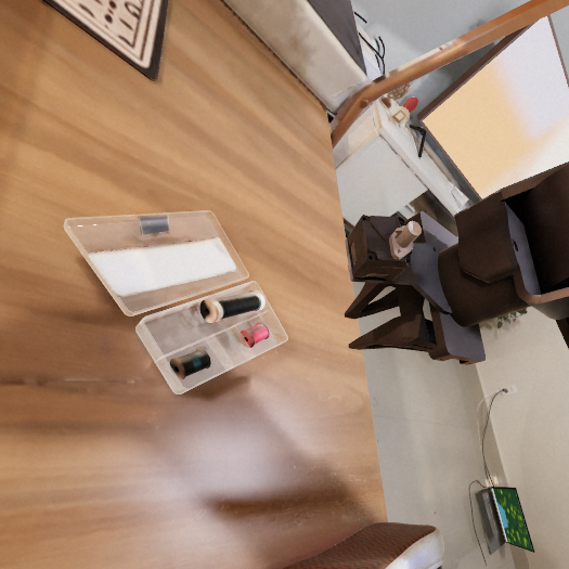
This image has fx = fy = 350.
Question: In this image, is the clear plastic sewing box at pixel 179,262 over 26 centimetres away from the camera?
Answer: Yes.

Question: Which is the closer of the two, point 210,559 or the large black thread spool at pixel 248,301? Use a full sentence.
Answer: Between point 210,559 and the large black thread spool at pixel 248,301, the lens is nearest to point 210,559.

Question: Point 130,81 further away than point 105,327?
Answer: Yes.

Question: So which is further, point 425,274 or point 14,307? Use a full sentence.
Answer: Looking at point 425,274 and point 14,307, the one further back is point 14,307.

